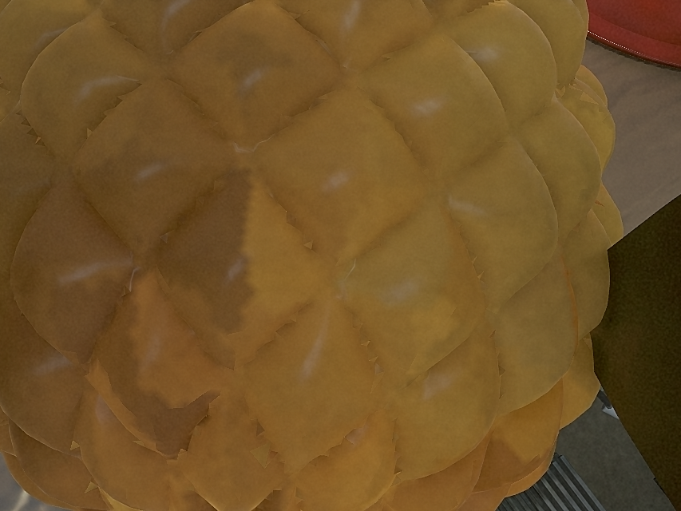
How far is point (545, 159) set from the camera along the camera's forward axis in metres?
0.081

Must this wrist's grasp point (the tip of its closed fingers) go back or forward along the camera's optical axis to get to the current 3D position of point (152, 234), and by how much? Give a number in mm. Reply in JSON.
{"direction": "back", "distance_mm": 23}

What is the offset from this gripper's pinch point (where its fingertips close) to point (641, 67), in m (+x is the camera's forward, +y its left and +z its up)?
(0.169, -0.103, 0.064)

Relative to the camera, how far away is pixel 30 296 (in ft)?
0.229

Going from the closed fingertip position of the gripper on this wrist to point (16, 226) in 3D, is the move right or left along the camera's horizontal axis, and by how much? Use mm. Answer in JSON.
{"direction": "left", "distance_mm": 22}

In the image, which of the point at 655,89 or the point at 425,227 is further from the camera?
the point at 655,89

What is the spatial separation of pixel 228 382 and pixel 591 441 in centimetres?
110.9

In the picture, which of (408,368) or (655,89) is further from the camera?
(655,89)

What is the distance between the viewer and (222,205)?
0.222 feet

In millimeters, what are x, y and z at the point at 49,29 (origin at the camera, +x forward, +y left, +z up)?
(80, 29, 22)

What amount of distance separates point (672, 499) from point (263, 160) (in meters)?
0.047

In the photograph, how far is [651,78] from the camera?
0.853 ft

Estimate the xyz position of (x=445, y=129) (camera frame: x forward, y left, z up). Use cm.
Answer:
(7.2, -0.9, 1.1)

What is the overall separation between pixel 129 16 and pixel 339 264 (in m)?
0.030

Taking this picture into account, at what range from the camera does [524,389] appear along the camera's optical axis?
3.11 inches

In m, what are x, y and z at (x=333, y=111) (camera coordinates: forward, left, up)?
(0.070, 0.001, 0.012)

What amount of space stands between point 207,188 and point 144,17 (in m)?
0.017

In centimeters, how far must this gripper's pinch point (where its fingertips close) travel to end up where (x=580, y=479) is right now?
70.6

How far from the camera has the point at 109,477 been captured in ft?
0.244

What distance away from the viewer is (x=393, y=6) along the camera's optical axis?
0.074m

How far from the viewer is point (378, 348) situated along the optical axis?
71 mm

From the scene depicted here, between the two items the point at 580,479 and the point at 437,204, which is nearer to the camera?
the point at 437,204

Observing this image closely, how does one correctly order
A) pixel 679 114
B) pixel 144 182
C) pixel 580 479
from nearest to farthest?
pixel 144 182 → pixel 679 114 → pixel 580 479

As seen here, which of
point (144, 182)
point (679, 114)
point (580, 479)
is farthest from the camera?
point (580, 479)

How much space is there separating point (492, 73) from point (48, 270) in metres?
0.045

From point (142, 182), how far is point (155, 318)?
0.012m

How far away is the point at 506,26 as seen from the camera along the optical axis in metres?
0.080
